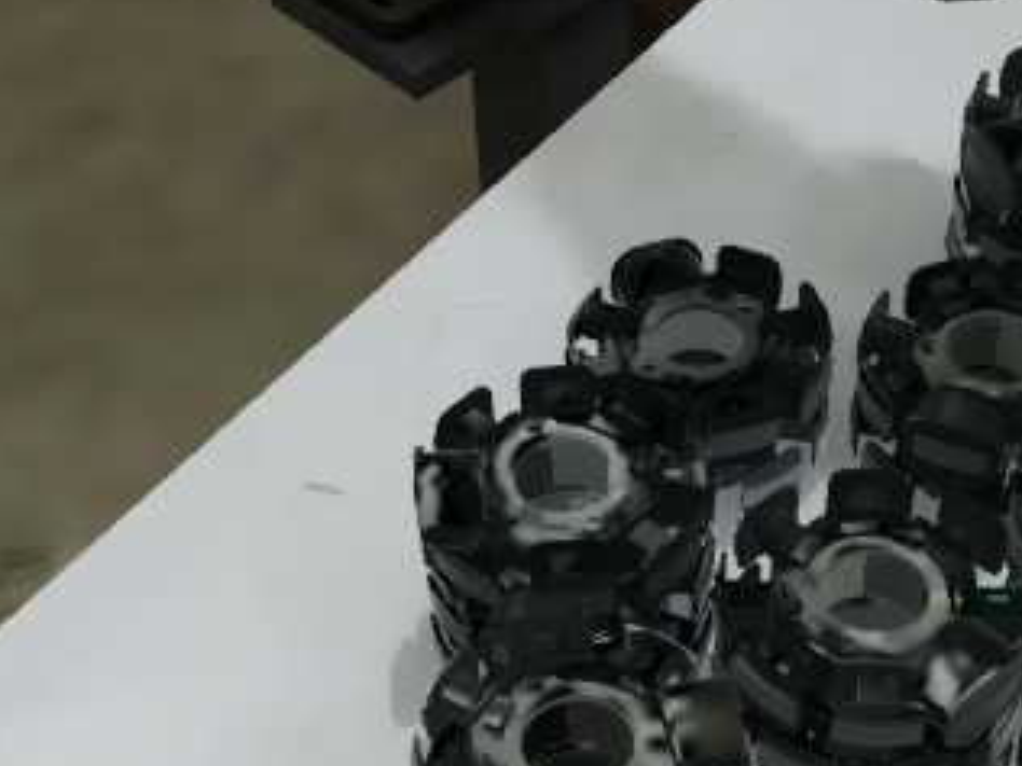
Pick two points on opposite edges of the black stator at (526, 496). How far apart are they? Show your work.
Actual size ≈ 8.4 cm
Edge pixels: (413, 496), (714, 496)
Size in pixels = 714 - 413 = 301 px
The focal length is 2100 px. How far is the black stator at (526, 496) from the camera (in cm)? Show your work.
Depth = focal length * actual size / size in pixels = 2100 * 8.4 / 301 = 58.6 cm
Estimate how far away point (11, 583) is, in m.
1.272
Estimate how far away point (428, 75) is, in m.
0.828
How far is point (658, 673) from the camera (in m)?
0.548
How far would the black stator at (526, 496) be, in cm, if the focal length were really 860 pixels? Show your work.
Depth = focal length * actual size / size in pixels = 860 * 8.4 / 301 = 24.0 cm
